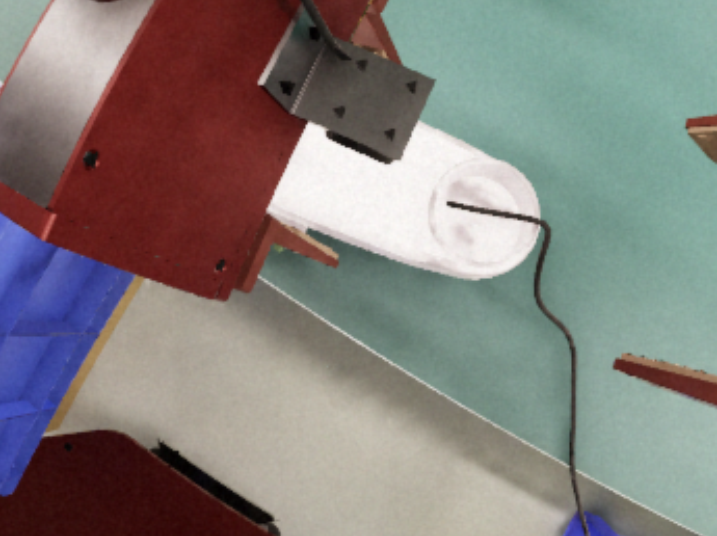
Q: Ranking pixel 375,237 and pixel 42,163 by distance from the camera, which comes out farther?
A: pixel 375,237
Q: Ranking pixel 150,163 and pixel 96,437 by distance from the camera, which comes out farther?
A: pixel 96,437
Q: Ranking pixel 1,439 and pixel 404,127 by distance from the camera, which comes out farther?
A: pixel 1,439
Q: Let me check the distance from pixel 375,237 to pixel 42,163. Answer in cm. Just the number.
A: 15.7
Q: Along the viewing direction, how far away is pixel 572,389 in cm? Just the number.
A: 28.7
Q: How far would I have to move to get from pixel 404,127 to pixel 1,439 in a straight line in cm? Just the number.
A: 70.2
